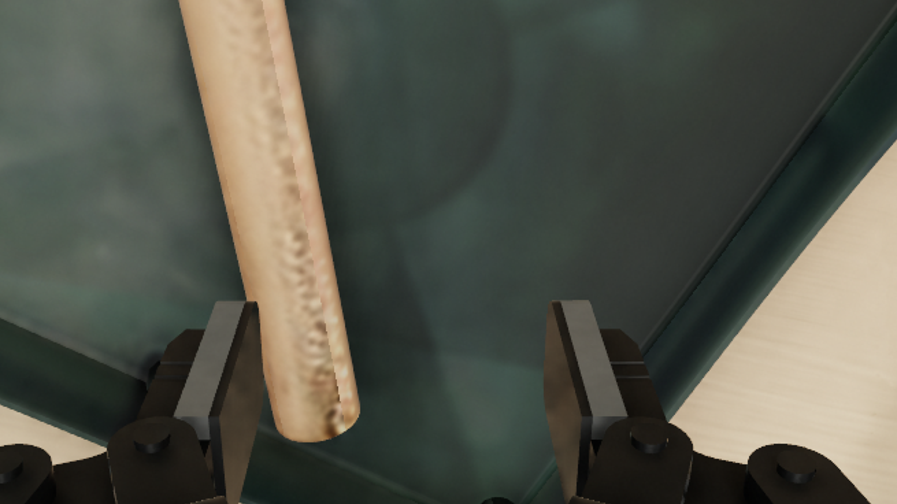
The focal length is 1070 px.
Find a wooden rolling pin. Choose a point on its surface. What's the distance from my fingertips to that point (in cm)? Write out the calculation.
Where the fingertips would meet: pixel (403, 356), depth: about 18.8 cm
Wooden rolling pin: pixel (274, 229), depth: about 31.1 cm
Forward = object depth - fingertip depth = 31.1 - 18.8 = 12.3 cm
Right of the fingertips: about -3.9 cm
Down from the fingertips: about -2.0 cm
Total distance = sqrt(forward^2 + right^2 + down^2) = sqrt(12.3^2 + (-3.9)^2 + (-2.0)^2) = 13.1 cm
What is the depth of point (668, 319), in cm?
35.3
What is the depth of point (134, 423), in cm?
15.0
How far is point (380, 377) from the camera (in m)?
0.364
